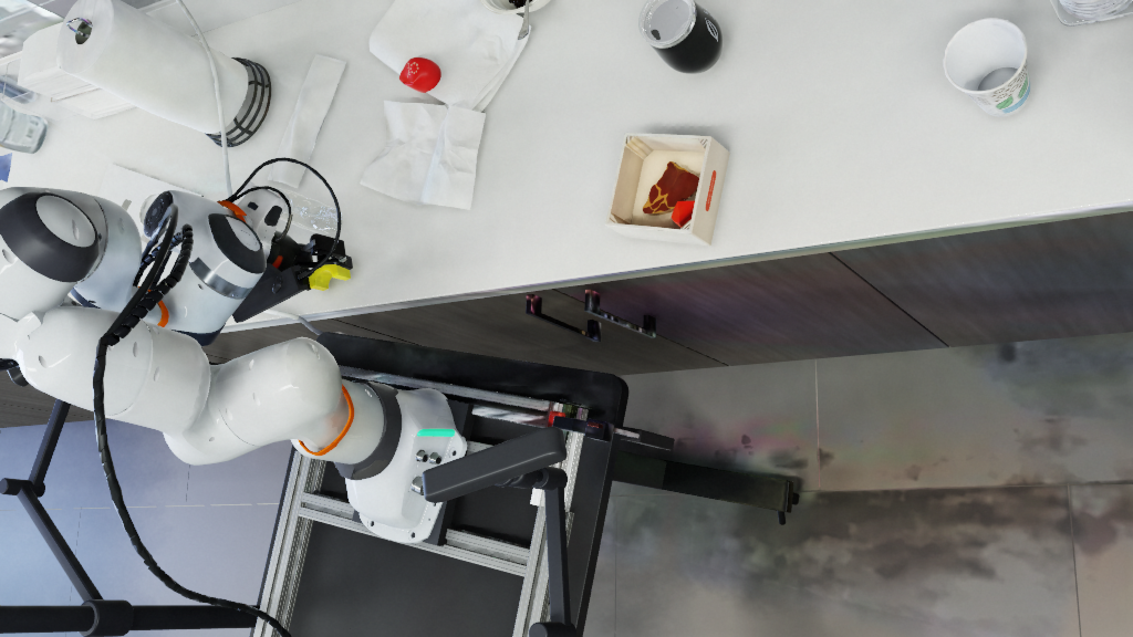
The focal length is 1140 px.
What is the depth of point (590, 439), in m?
1.59
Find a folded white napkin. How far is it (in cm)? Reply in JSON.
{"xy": [313, 83], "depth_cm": 197.9}
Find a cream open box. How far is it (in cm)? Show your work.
Location: (647, 162)
Edges: (657, 241), (678, 134)
Apparent size = √((678 − 657)² + (241 − 134)²) = 109 px
Real size ≈ 14.5 cm
Depth = focal length × real size ÷ apparent size = 1140 × 14.5 ÷ 109 = 151.7 cm
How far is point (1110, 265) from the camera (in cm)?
154.9
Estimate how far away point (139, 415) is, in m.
1.25
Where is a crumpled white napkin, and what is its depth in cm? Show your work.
Location: (445, 146)
Edges: (414, 204), (429, 104)
Apparent size = √((429 − 414)² + (204 − 104)²) = 101 px
Real size ≈ 16.1 cm
Depth = focal length × real size ÷ apparent size = 1140 × 16.1 ÷ 101 = 181.7 cm
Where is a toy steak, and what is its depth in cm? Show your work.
Location: (676, 186)
Edges: (655, 215), (687, 170)
Apparent size = √((687 − 655)² + (215 − 170)²) = 55 px
Real size ≈ 7.5 cm
Depth = focal length × real size ÷ apparent size = 1140 × 7.5 ÷ 55 = 155.5 cm
